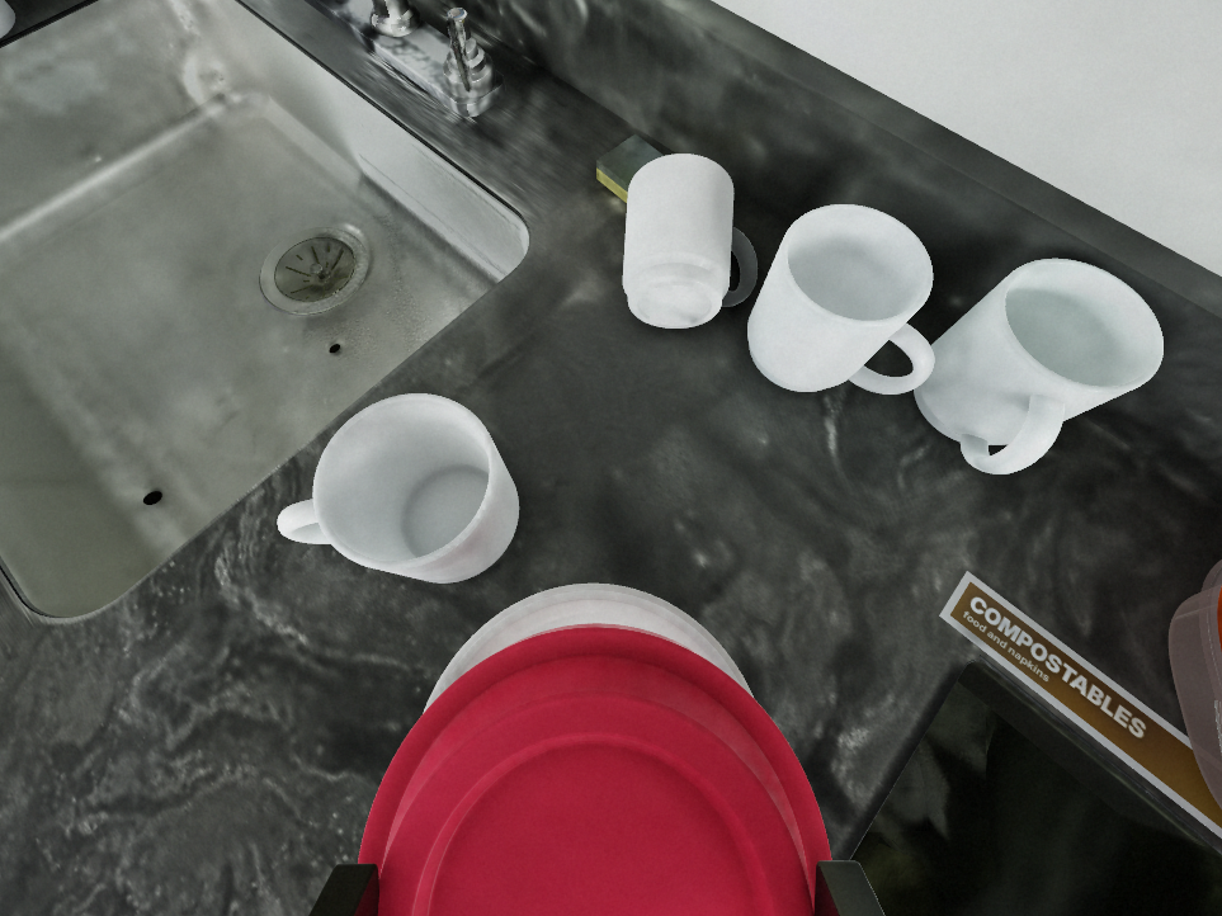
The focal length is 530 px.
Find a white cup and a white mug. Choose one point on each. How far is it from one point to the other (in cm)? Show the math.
White cup: at (666, 223), depth: about 31.3 cm
White mug: at (443, 516), depth: about 30.7 cm
Gap in the image plane: about 21.6 cm
Depth gap = 31.3 - 30.7 = 0.6 cm
Distance = sqrt(gap in the image plane^2 + depth gap^2) = sqrt(21.6^2 + 0.6^2) = 21.6 cm
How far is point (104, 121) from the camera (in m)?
0.56
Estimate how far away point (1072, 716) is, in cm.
27.5
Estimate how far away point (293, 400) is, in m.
0.51
